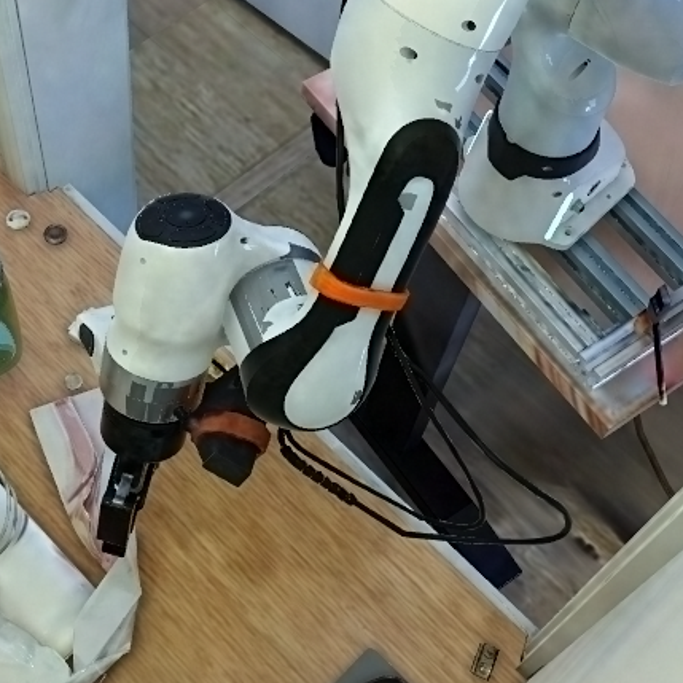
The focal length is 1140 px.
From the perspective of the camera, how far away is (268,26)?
2.523 metres

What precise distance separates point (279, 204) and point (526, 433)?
26.25 inches

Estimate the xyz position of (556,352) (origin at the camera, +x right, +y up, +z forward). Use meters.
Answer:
(0.249, -0.013, 1.339)

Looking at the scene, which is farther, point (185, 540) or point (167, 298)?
point (185, 540)

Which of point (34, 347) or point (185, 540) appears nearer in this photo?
point (185, 540)

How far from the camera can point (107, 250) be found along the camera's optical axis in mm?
1326

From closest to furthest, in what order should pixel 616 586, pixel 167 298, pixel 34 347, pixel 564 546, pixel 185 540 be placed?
pixel 167 298, pixel 616 586, pixel 185 540, pixel 34 347, pixel 564 546

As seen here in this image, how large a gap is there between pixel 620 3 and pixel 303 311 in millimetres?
434

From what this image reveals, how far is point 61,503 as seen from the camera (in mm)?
1171

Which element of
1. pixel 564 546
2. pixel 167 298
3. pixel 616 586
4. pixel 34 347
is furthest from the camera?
pixel 564 546

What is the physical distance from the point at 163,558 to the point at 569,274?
598 millimetres

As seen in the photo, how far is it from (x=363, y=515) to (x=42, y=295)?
17.38 inches

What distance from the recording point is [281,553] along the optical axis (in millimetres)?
1176

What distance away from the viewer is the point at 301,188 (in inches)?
91.27

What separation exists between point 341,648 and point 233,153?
4.616 ft

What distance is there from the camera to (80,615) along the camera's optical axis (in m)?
1.074

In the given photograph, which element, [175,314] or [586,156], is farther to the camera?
[586,156]

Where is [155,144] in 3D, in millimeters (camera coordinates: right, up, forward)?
(-384, 407, 2329)

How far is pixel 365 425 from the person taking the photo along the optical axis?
1920mm

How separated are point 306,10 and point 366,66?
174.2 cm

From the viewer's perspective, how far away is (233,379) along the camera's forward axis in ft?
3.187

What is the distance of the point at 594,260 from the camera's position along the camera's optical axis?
1.380 meters

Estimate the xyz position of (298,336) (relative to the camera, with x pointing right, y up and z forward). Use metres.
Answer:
(-0.031, 0.003, 0.807)
